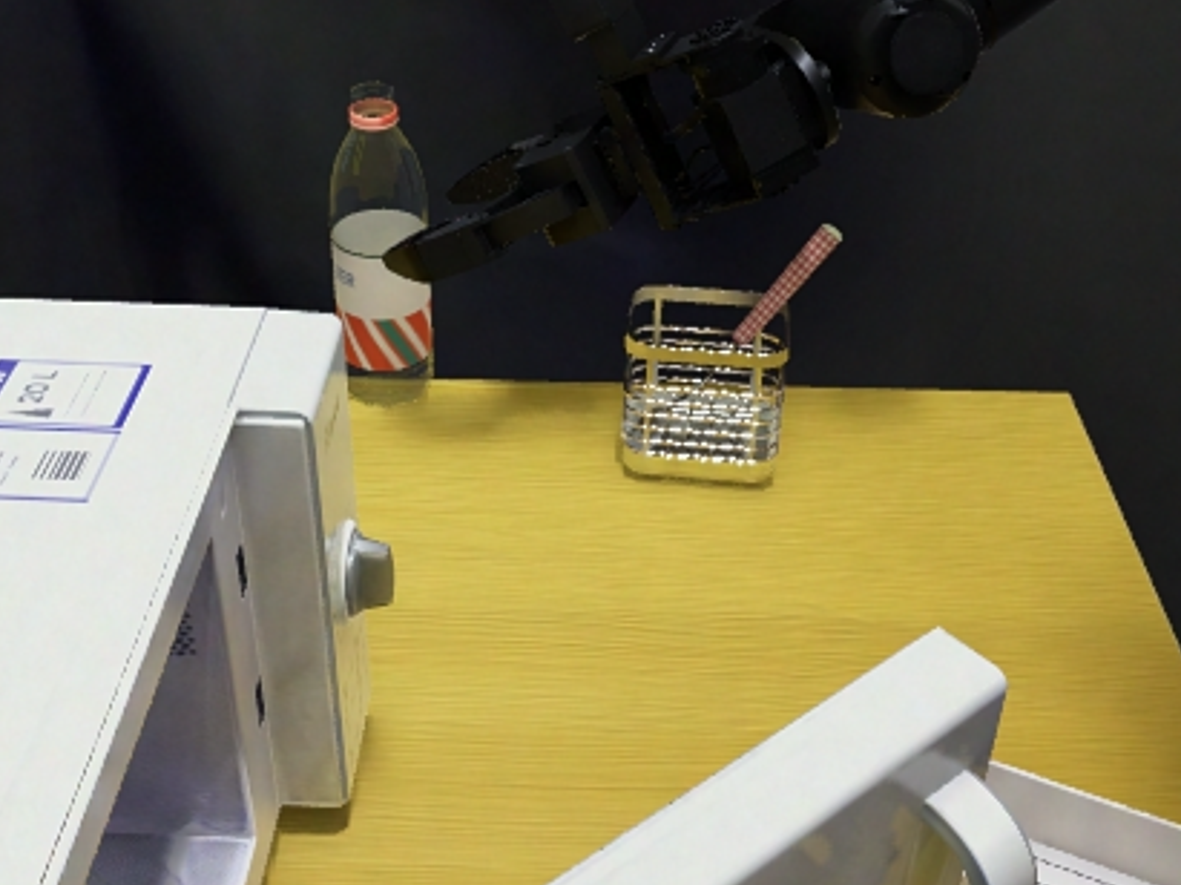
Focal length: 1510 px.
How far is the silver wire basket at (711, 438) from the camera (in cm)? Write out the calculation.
Physical span ≈ 10.6 cm
Opposite edges: (623, 377), (784, 389)
Span in the image = √((784 − 623)² + (389 − 377)²) = 161 px
Depth = focal length × physical span ÷ span in the image = 1510 × 10.6 ÷ 161 = 99.4 cm
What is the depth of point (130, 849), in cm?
67.8
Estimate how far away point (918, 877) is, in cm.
51.7
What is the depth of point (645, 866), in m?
0.426
